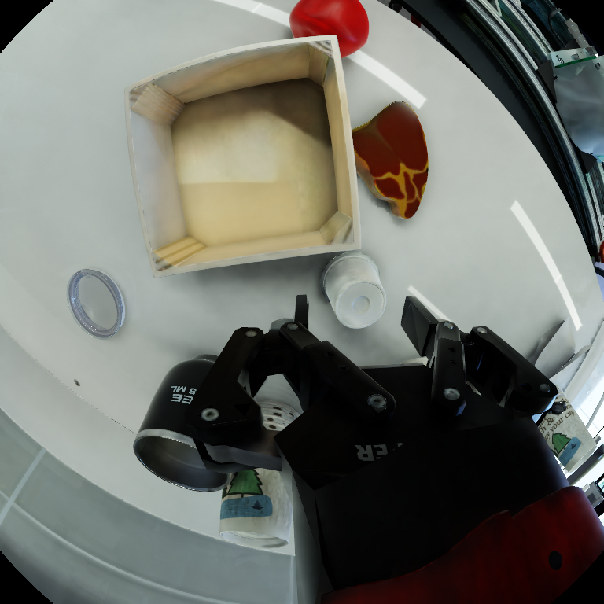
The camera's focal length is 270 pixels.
In camera coordinates, the cream open box at (215, 165) has a depth of 7.2 in.
The range from the camera to the clear tumbler lid at (105, 321) is 9.2 in.
From the surface at (26, 246) to the cream open box at (215, 165) it is 11.0 in.
Along the camera's viewing axis, the surface at (171, 538) is 9.1 in out.
